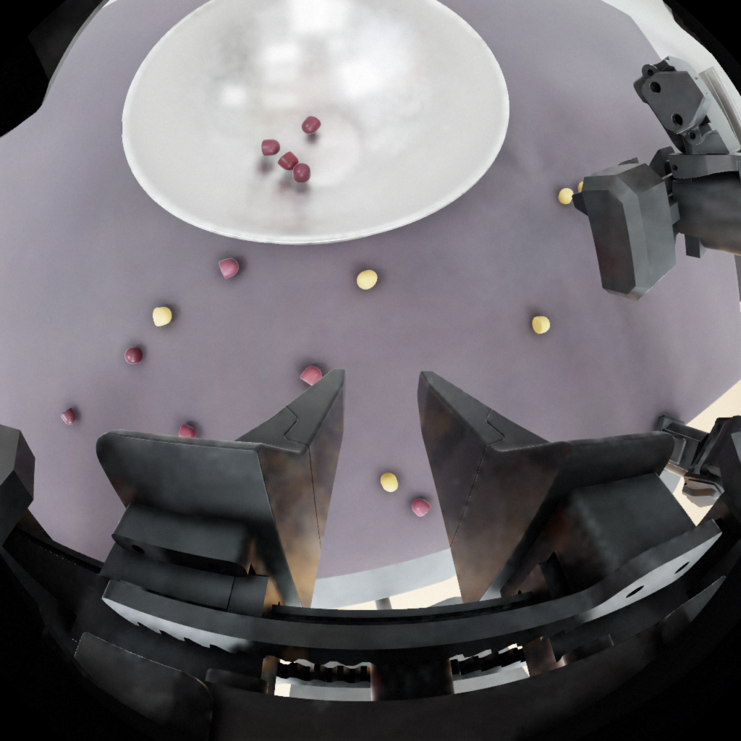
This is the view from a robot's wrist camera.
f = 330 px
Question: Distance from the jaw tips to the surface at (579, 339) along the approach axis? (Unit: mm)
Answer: 131 millimetres.

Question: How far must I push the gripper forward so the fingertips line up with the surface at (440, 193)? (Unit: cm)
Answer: 8.7 centimetres.

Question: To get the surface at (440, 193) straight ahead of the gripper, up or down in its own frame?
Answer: Up.

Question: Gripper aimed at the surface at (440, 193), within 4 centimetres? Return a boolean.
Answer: False

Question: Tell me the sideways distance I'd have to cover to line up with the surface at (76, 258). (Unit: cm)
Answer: Left by 24.5 centimetres.

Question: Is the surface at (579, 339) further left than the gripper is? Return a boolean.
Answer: False

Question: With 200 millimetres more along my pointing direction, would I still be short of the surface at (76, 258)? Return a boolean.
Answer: False

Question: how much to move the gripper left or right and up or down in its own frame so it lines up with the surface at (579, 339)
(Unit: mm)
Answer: Right by 181 millimetres; down by 35 millimetres.

